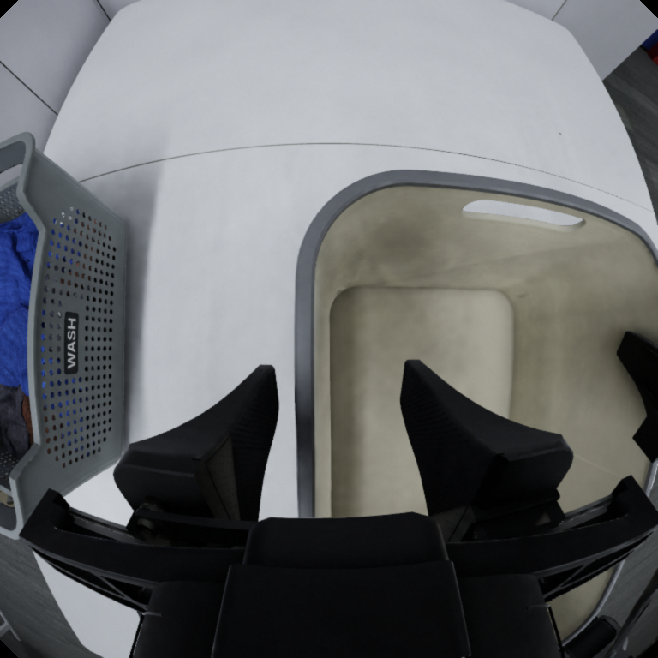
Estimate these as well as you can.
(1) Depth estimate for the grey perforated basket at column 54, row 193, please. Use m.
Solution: 0.18
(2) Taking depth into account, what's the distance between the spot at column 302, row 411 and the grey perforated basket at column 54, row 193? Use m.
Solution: 0.29
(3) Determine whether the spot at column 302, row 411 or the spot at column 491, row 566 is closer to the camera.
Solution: spot at column 491, row 566
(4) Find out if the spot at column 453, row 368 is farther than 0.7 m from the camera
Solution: No.
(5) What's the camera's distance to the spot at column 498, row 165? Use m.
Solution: 0.35
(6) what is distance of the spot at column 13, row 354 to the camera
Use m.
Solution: 0.24
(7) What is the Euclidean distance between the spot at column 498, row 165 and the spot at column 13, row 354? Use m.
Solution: 0.68
